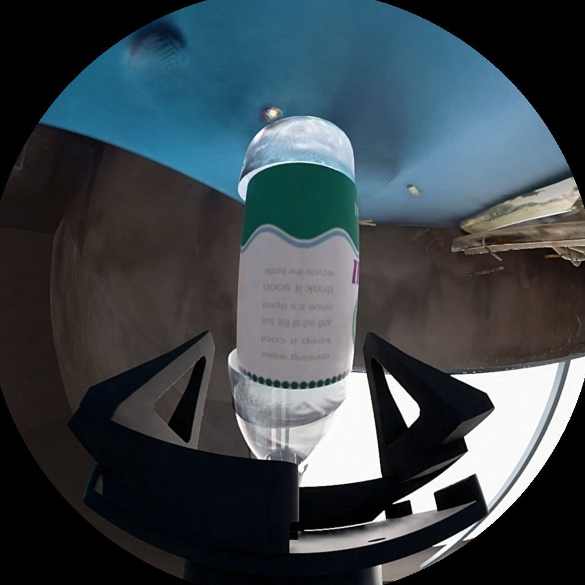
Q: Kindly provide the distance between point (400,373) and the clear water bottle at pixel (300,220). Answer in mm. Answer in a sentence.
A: They're about 71 millimetres apart.
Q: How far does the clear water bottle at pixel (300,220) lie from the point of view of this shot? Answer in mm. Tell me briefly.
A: Roughly 75 millimetres from the viewpoint.
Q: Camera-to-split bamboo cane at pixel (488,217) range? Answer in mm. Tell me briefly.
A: Looks like 131 millimetres.
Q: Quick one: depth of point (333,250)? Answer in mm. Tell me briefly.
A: 77 millimetres, roughly.
